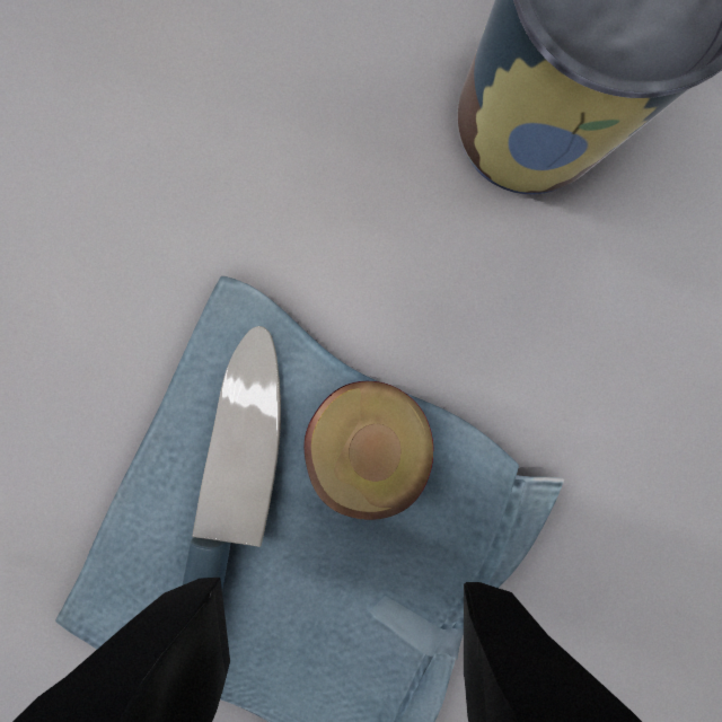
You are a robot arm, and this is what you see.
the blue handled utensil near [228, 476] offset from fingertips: left: 46 mm; up: 18 mm; forward: 46 mm
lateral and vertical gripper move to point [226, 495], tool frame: left: 47 mm; up: 11 mm
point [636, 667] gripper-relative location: right: 124 mm; down: 72 mm; forward: 63 mm
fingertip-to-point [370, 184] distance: 149 mm
